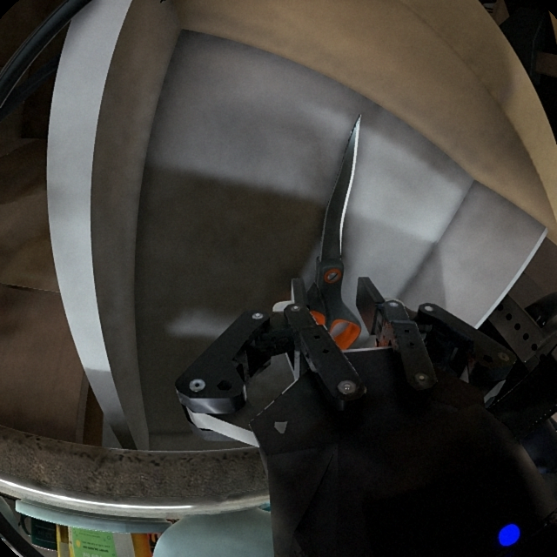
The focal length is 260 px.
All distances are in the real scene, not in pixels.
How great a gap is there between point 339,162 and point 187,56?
0.099 m

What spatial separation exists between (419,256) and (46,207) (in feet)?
1.484

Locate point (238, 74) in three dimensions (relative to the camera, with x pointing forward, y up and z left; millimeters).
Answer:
(94, 94, 19)

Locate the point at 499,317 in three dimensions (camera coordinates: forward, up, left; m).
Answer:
(0.176, -0.035, -0.200)

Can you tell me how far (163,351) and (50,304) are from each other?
0.364 ft

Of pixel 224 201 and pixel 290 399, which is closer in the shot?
pixel 290 399

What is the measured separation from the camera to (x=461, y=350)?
4.01 inches

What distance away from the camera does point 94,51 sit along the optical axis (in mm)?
27

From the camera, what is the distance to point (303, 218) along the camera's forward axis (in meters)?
0.155

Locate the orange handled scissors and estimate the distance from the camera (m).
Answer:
(328, 276), 0.172 m

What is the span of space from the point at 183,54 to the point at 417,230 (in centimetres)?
19.6

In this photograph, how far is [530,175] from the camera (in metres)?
0.063

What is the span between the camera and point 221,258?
15.9cm

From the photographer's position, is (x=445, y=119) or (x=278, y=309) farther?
(x=278, y=309)

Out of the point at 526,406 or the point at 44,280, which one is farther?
the point at 44,280

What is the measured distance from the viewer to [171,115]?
9.9 cm

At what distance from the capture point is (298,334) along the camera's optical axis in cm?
9.9

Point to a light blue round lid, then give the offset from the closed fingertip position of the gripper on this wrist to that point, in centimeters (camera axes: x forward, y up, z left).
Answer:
(107,520), offset (-5.3, -19.8, 17.9)

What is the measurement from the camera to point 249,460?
10.7cm
